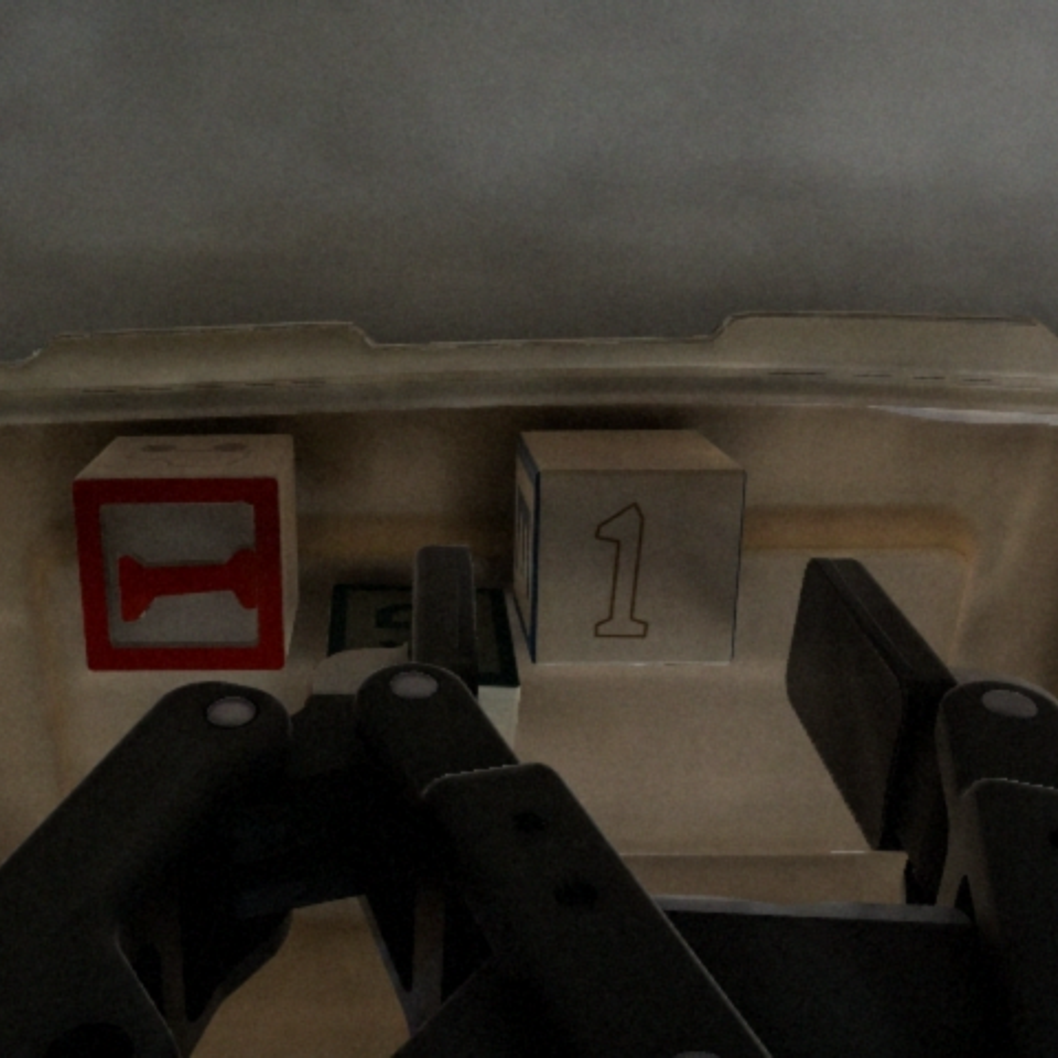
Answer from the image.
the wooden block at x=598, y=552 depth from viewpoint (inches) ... 7.0
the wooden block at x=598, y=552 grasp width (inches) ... 1.4
